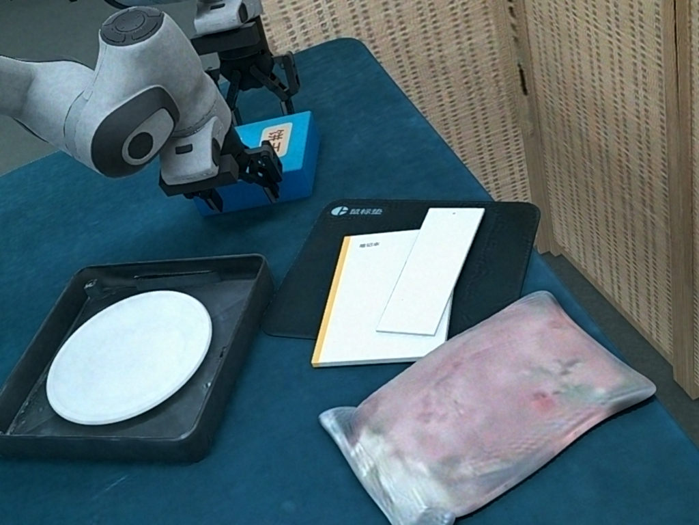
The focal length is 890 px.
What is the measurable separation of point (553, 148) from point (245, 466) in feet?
3.697

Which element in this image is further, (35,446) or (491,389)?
(35,446)

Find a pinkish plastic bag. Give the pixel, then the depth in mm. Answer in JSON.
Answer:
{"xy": [449, 450], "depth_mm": 828}

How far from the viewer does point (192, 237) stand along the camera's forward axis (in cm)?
124.2

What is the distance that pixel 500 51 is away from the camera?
1739mm

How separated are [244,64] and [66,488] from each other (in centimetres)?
65.3

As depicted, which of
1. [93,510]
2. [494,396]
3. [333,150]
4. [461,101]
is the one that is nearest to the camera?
[494,396]

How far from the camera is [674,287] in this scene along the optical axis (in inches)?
60.97

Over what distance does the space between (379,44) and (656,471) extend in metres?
1.088

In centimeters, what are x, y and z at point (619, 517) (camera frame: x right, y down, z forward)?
(22.9, 21.6, 75.9)

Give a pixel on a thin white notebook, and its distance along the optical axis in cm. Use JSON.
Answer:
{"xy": [355, 290], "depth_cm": 105.1}

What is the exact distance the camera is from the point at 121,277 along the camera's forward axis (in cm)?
118.0

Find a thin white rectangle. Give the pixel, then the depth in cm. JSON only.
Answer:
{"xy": [419, 304], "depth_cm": 99.8}

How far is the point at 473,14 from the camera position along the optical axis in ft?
5.502

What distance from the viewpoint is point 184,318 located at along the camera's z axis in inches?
42.91

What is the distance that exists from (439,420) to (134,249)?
588 millimetres

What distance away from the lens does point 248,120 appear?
56.91 inches

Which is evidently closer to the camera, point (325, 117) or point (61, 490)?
point (61, 490)

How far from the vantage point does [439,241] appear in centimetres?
106.9

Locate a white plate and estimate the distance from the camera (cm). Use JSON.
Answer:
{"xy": [119, 358], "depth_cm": 108.4}

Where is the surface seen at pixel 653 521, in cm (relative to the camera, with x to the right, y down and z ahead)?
(25.4, 21.6, 74.8)
